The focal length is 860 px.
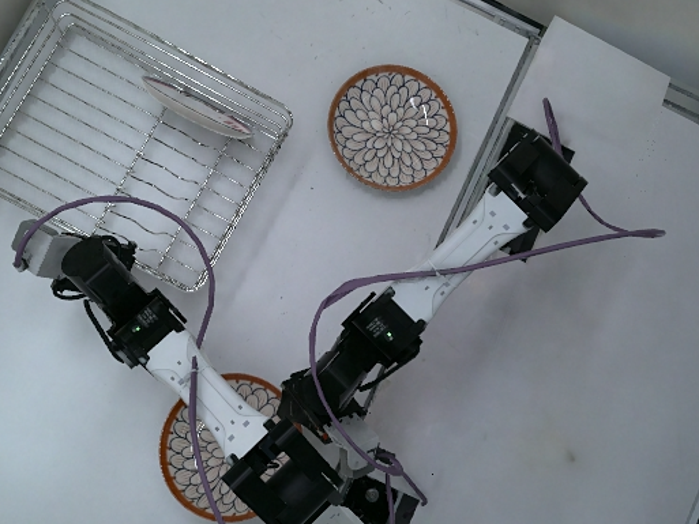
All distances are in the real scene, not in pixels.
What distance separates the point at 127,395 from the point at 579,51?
0.918 metres

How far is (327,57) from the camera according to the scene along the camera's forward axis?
1.392 m

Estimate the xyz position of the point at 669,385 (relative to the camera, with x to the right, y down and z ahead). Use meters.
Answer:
(0.507, 0.197, 1.367)

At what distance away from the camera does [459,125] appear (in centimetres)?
140.1

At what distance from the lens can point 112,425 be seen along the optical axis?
4.117 ft

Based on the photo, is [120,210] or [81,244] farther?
[120,210]

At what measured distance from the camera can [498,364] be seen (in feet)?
4.388

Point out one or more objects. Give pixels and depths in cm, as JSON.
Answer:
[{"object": "plate", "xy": [414, 139], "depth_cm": 137.8}, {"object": "silver wire dish rack", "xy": [217, 252], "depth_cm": 123.4}]

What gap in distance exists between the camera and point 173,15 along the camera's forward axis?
1.371m

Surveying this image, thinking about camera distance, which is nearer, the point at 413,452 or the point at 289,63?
the point at 413,452

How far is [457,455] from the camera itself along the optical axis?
1.305 metres

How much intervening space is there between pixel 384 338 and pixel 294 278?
0.345m

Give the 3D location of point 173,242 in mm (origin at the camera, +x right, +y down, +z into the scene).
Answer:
(-269, -29, 1311)

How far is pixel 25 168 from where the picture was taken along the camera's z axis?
1.302 meters

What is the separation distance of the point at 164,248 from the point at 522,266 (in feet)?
1.843

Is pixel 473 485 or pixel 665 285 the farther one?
pixel 665 285

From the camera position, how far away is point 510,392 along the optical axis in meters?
1.332

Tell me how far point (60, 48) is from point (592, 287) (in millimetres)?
918
